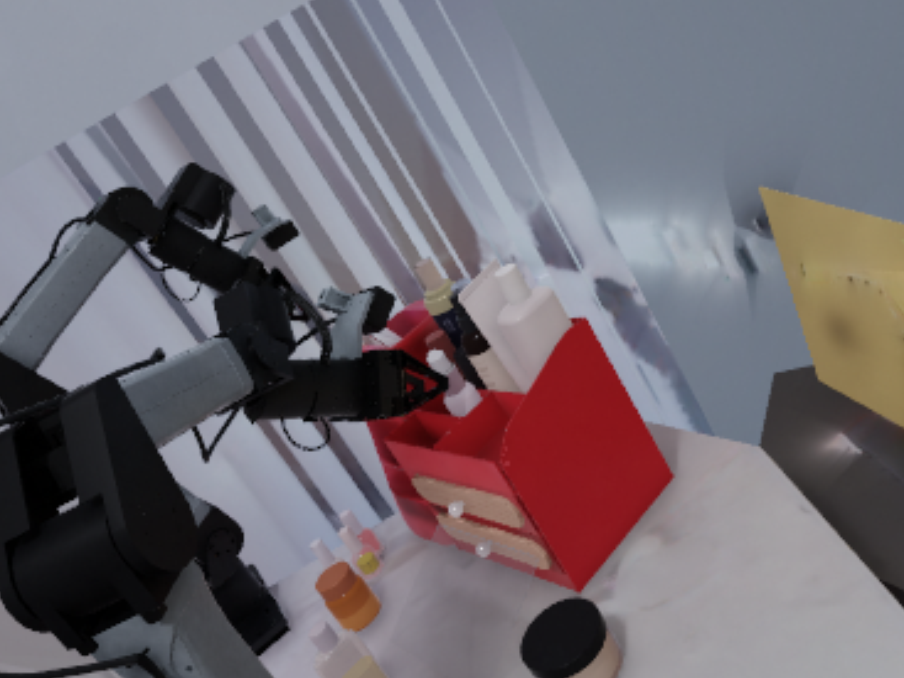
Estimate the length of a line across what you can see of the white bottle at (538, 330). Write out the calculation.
Actual size ≈ 6.4 cm
Edges: (512, 346), (566, 314)
Apparent size = √((566 − 512)² + (346 − 314)²) = 63 px
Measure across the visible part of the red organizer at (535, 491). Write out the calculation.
Actual size ≈ 23.0 cm
Edges: (483, 390), (584, 586)
Apparent size = √((584 − 483)² + (586 − 390)²) = 220 px
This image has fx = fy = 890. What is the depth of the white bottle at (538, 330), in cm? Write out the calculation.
Distance from the camera = focal length × actual size ÷ apparent size = 890 × 6.4 ÷ 63 = 90.4 cm
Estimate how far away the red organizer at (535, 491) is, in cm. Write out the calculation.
Distance from the camera = focal length × actual size ÷ apparent size = 890 × 23.0 ÷ 220 = 93.0 cm
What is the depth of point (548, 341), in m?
0.889
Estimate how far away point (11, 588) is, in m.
0.505
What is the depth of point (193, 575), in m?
0.550
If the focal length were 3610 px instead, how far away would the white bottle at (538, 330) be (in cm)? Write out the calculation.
Distance from the camera = focal length × actual size ÷ apparent size = 3610 × 6.4 ÷ 63 = 366.7 cm
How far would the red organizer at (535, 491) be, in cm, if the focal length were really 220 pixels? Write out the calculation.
Distance from the camera = focal length × actual size ÷ apparent size = 220 × 23.0 ÷ 220 = 23.0 cm
